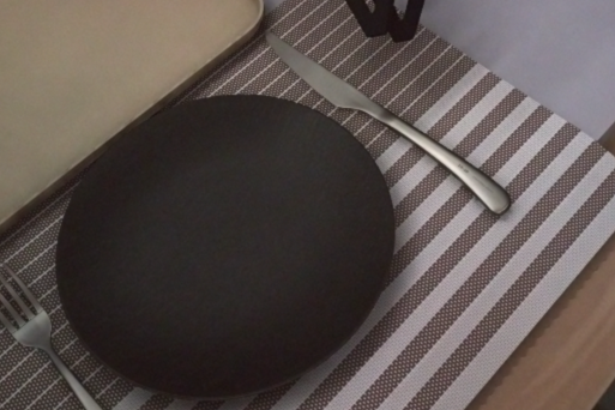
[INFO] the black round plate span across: 21 centimeters
